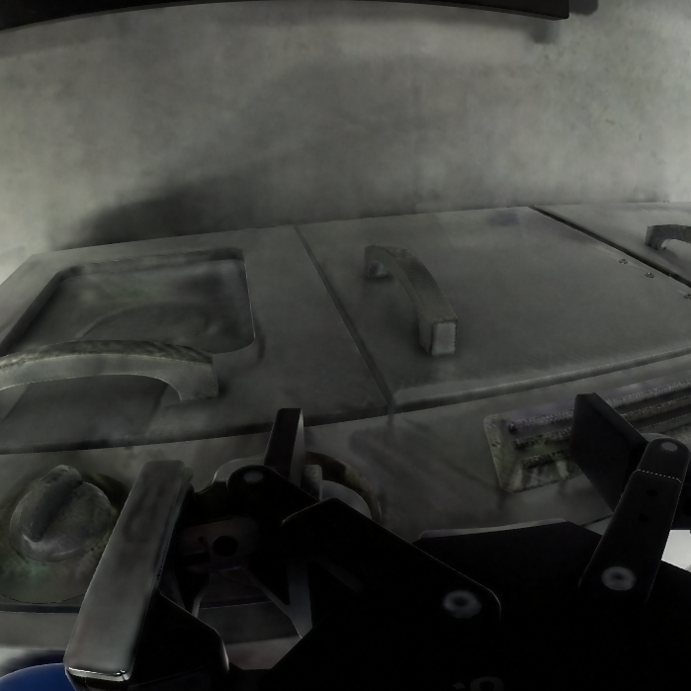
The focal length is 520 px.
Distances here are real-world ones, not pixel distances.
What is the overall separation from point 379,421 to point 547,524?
0.10 meters

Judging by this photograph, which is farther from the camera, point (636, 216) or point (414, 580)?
point (636, 216)

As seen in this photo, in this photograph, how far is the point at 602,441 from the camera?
5.34 inches

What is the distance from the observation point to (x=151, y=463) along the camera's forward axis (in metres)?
0.11

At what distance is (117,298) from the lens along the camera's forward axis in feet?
1.09

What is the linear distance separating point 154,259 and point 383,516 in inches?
12.08

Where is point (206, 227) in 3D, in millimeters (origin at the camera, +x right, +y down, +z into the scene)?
(-135, -113, 486)

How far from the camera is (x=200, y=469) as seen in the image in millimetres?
173

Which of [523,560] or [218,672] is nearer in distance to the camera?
[218,672]

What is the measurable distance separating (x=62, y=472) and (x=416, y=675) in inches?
5.03

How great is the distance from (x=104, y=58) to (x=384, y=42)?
0.863 ft

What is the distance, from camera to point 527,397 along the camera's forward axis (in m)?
0.20

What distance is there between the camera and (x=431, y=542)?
0.306 feet

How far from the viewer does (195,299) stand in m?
0.33

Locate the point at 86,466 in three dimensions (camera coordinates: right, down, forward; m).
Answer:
(-0.094, 0.045, 0.172)

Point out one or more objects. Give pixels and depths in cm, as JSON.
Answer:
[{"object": "oven knob", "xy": [79, 509], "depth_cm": 14.2}]

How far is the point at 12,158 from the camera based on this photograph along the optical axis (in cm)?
40.9

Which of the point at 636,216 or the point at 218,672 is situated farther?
the point at 636,216
